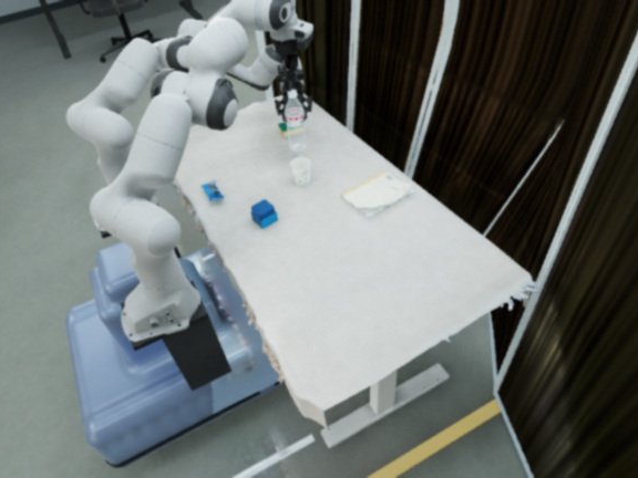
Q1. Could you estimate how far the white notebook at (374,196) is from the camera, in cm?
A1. The white notebook at (374,196) appears at a camera distance of 156cm.

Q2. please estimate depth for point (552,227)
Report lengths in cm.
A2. Seen from the camera, point (552,227) lies at a depth of 124cm.

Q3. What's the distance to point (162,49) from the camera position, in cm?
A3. The depth at point (162,49) is 141cm.

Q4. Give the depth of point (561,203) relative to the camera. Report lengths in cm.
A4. The z-distance from the camera to point (561,203) is 119cm.

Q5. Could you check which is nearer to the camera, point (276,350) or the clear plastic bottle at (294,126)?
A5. Between point (276,350) and the clear plastic bottle at (294,126), the one more in the foreground is point (276,350).

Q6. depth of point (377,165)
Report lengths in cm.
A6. The estimated depth of point (377,165) from the camera is 169cm.

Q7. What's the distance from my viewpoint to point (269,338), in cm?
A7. Looking through the camera, point (269,338) is about 121cm away.

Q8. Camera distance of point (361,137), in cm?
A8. Relative to the camera, point (361,137) sits at a depth of 232cm.

